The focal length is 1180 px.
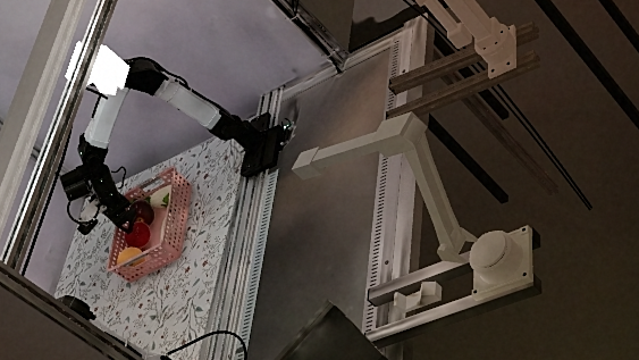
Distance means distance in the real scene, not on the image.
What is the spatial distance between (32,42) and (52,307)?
4.724 ft

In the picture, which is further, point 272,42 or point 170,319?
point 272,42

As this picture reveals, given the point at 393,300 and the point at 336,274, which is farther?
the point at 336,274

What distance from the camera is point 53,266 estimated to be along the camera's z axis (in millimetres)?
3536

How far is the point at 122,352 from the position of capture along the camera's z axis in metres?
2.123

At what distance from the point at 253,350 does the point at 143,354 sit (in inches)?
10.56

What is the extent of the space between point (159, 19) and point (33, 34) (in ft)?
1.234

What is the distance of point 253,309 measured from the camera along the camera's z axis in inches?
109.52

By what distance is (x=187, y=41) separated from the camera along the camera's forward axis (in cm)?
322.5

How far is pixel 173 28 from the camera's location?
10.483 feet

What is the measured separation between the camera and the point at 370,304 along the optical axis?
2.523 meters

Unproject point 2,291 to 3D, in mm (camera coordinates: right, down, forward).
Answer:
(-534, 188, 1974)

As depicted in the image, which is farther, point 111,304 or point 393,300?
point 111,304

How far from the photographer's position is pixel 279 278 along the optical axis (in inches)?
109.91

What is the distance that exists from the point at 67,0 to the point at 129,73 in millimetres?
465

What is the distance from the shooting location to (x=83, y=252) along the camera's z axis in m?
3.489

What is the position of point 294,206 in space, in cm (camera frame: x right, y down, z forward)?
(-6.2, 6.5, 293.0)
